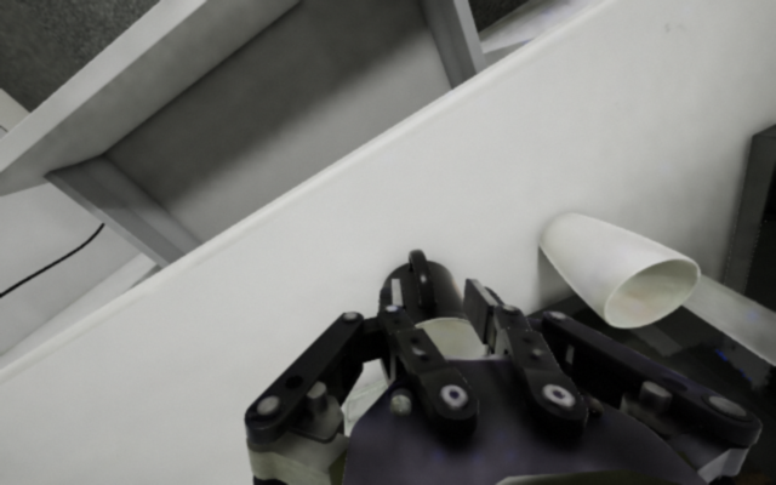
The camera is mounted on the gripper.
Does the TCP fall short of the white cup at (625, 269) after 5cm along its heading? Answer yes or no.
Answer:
no
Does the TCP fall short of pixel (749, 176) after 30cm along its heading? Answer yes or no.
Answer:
no
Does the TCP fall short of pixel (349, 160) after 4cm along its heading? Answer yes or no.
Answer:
yes
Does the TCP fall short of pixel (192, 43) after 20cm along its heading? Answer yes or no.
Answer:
no
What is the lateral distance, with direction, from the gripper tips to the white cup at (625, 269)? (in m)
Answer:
Best guess: 0.145m right.
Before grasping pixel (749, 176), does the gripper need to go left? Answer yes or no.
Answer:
no
